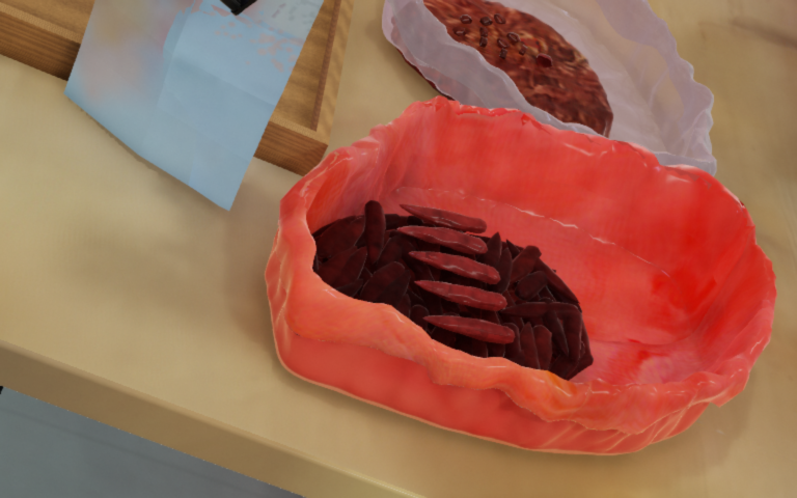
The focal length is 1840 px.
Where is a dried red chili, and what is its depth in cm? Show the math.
Location: (462, 241)
Opposite edges: (408, 226), (487, 250)
Size in the image = sqrt((487 - 408)^2 + (250 - 226)^2) = 83 px
Actual size: about 4.4 cm
Depth = focal length * actual size / size in the image = 1840 * 4.4 / 83 = 97.5 cm
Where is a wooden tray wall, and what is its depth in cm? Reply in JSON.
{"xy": [331, 66], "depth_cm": 104.9}
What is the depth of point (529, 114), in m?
1.035
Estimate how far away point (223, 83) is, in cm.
90.9
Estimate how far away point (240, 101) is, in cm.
91.0
